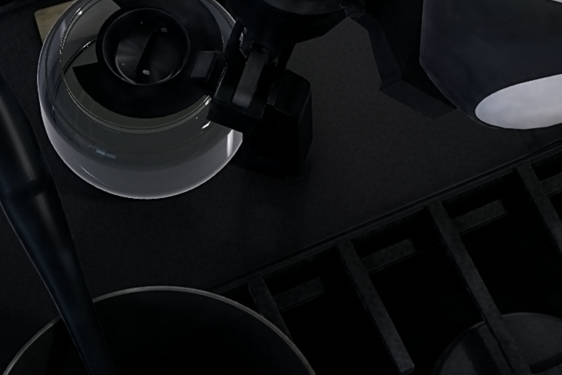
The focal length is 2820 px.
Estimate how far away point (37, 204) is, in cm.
148.9
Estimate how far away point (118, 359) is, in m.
1.589
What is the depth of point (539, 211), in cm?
168.6
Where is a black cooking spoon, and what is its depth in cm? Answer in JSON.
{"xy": [7, 161], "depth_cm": 147.9}
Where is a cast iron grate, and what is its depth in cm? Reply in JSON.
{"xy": [539, 195], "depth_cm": 169.0}
